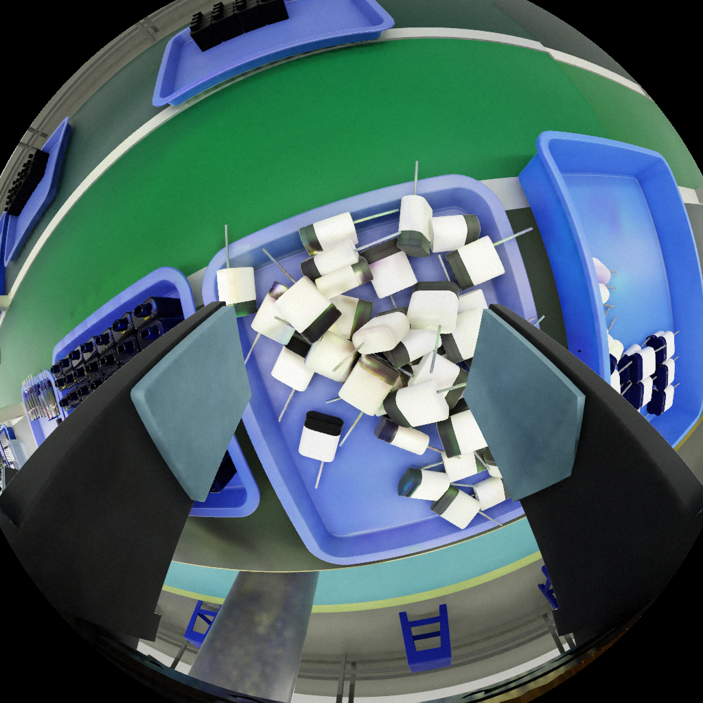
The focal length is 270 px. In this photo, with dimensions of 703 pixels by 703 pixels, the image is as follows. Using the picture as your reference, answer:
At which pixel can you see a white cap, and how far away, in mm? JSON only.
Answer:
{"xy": [319, 430], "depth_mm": 264}

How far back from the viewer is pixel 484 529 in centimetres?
25.5

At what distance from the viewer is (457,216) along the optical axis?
0.699 feet

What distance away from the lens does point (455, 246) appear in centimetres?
23.4

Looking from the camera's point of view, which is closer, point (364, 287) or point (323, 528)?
point (364, 287)

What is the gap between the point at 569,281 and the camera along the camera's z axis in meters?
0.216

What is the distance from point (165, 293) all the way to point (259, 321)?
15.4 cm

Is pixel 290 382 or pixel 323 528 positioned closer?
pixel 290 382

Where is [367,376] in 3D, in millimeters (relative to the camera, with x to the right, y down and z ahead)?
(14, 22, 238)

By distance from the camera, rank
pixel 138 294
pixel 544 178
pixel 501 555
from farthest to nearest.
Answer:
pixel 501 555 > pixel 138 294 > pixel 544 178

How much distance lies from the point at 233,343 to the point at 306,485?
282 mm

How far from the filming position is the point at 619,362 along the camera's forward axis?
9.60 inches

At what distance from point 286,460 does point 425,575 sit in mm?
1609

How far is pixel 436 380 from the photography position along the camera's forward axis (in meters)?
0.233

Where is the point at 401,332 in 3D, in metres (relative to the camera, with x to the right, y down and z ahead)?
(0.041, -0.015, 0.218)

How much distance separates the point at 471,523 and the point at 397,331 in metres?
0.255

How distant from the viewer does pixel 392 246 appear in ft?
0.762

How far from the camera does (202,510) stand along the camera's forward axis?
0.277m
